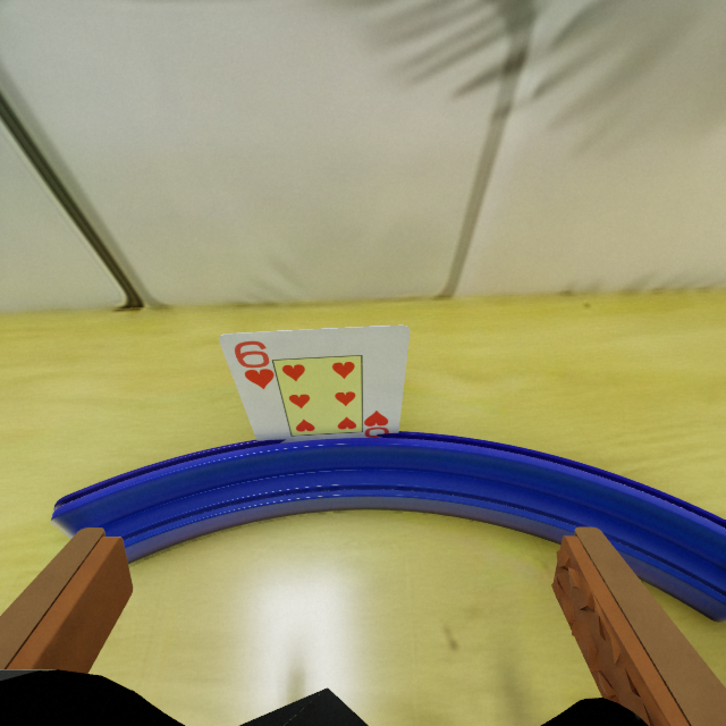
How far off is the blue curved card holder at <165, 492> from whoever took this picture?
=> about 8.4 inches
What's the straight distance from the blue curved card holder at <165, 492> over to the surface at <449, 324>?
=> about 7.2 inches
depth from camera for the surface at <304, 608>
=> about 8.5 inches
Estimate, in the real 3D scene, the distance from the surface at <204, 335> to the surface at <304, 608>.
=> about 6.5 inches
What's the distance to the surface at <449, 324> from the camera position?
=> about 11.8 inches
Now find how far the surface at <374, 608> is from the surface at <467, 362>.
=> about 5.5 inches
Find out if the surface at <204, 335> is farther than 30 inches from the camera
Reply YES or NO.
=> NO
